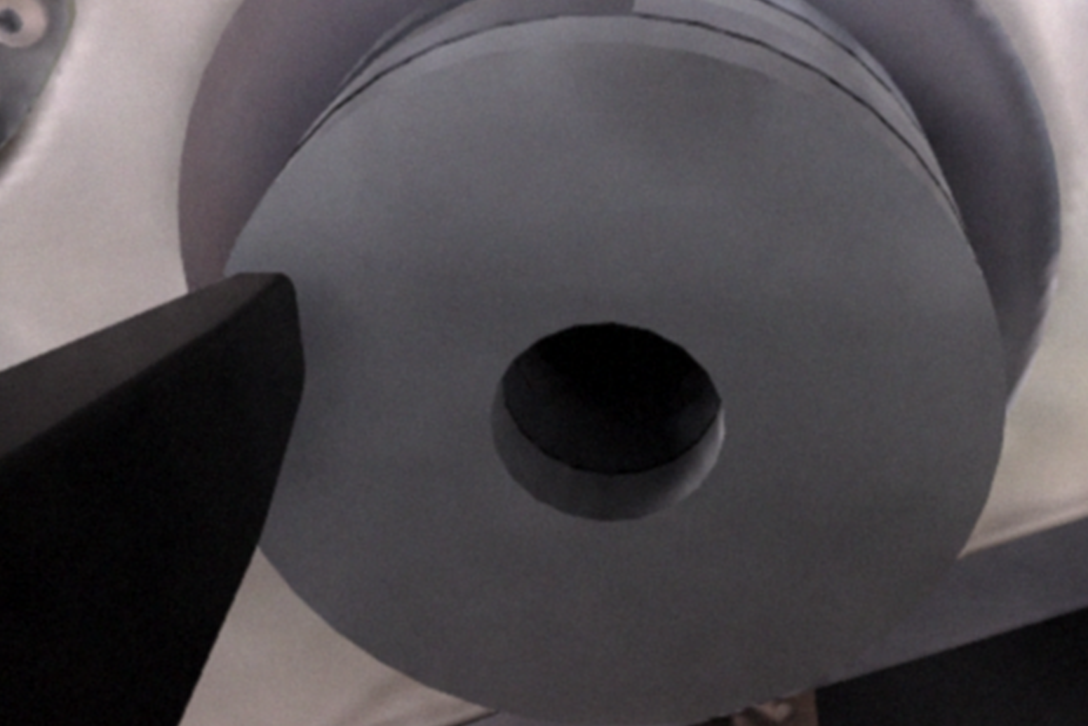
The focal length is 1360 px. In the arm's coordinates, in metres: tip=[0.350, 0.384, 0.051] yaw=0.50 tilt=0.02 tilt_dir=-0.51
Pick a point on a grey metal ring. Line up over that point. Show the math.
Grey metal ring: at (889, 118)
Where the gripper would land: (819, 283)
Gap right in the picture ≈ 0.006 m
Gap up in the picture ≈ 0.011 m
Picture right, in the arm's axes = (cos(yaw), sin(yaw)) = (cos(0.50), sin(0.50)) = (0.878, 0.479)
Picture up, in the arm's axes = (-sin(yaw), cos(yaw)) = (-0.479, 0.878)
Move = gap right × picture right + gap up × picture up = 0.006 × (0.878, 0.479) + 0.011 × (-0.479, 0.878) = (0.000, 0.013) m
Goal = tip + move = (0.350, 0.384) + (0.000, 0.013) = (0.350, 0.397) m
Distance to move = √(0.000² + 0.013²) = 0.013 m
Lined up before moving (within 0.02 m)? 0.013 < 0.02, so yes
